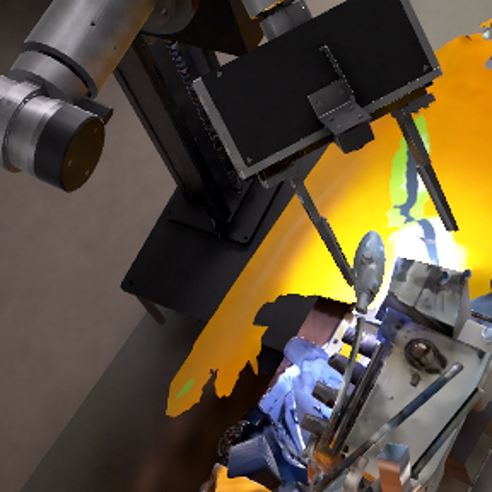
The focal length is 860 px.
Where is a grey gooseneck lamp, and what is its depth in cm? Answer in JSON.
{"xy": [364, 262], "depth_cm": 81.7}
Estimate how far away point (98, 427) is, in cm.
189.0
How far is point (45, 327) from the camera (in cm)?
204.9
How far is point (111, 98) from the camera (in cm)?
235.2
